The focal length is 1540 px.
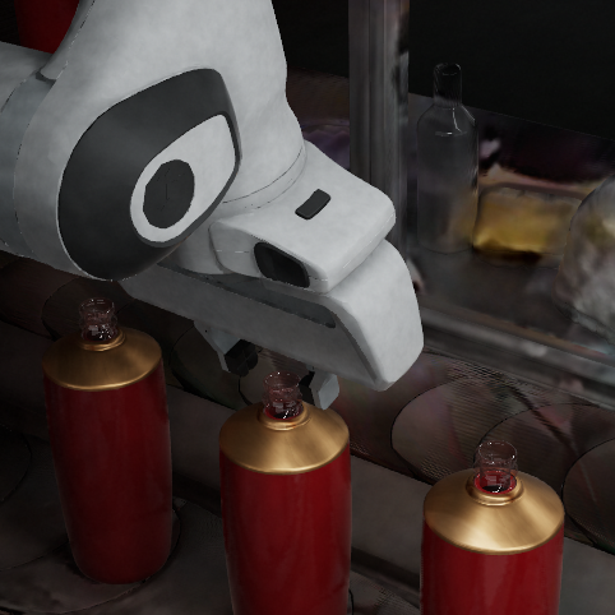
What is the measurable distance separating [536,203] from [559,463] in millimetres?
411

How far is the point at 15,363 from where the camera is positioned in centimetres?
131.2

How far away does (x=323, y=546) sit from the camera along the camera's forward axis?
36.41 inches

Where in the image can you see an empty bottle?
(451, 153)

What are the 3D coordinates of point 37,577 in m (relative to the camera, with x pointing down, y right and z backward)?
(0.190, -0.190, -1.077)

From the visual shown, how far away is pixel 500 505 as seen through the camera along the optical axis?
835 millimetres

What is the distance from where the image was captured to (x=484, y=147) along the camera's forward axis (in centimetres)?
174.1

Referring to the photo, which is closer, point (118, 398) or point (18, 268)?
point (118, 398)

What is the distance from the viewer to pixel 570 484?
45.65 inches

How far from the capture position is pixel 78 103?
67.1cm

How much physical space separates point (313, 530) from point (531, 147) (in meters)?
0.913

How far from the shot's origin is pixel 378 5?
1.339 metres

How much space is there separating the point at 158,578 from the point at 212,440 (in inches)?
6.20

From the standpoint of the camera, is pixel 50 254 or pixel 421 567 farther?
pixel 421 567

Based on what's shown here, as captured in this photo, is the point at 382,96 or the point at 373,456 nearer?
the point at 373,456

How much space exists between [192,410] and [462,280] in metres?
0.367

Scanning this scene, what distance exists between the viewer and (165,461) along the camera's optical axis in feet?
3.390

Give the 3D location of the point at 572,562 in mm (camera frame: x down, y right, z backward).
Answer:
(177, 184, -1062)
